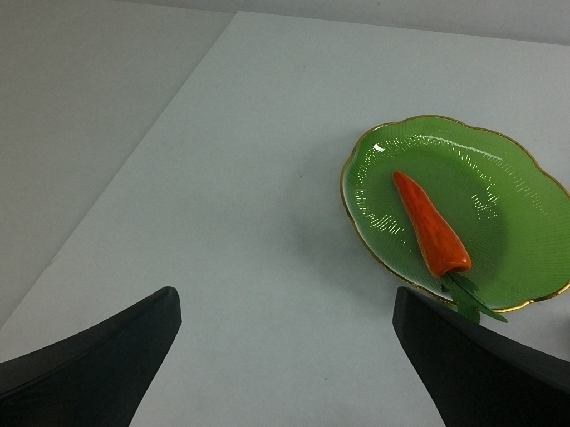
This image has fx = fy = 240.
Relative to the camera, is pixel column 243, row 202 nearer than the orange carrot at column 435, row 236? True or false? False
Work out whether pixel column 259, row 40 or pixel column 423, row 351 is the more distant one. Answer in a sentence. Between pixel column 259, row 40 and pixel column 423, row 351, the object deeper in the scene is pixel column 259, row 40.
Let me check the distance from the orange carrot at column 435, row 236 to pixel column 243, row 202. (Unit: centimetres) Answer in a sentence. The distance separating the orange carrot at column 435, row 236 and pixel column 243, row 202 is roughly 22.4cm.
